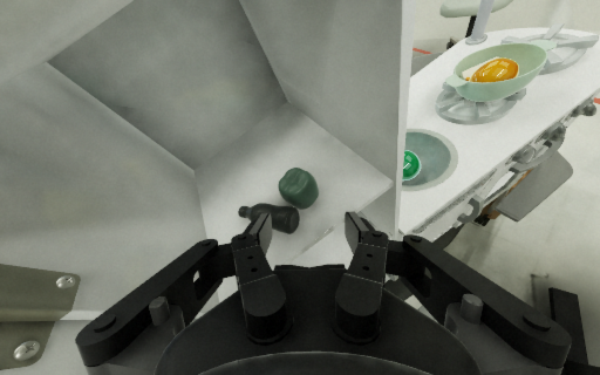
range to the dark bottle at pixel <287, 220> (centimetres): 20
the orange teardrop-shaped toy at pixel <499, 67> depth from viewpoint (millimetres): 315
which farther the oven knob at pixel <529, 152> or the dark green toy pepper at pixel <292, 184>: oven knob
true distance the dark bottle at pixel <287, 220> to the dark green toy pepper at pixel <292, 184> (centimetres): 4
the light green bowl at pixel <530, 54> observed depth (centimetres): 34
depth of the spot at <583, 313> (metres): 0.75
